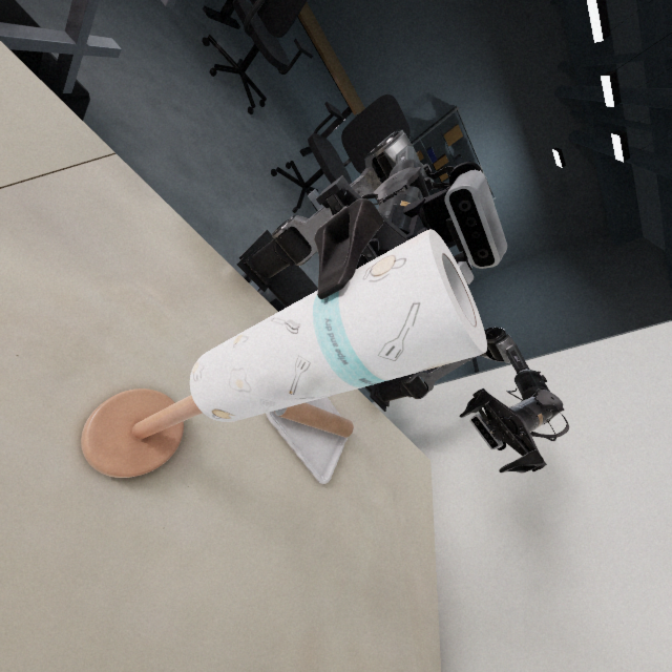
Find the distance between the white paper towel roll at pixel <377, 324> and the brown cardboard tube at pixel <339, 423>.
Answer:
About 25.0in.
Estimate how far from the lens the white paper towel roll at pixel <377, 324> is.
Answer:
About 6.0in.
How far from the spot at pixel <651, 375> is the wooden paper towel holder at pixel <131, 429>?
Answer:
About 57.1in.
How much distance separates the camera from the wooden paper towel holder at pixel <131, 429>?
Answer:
About 16.2in.
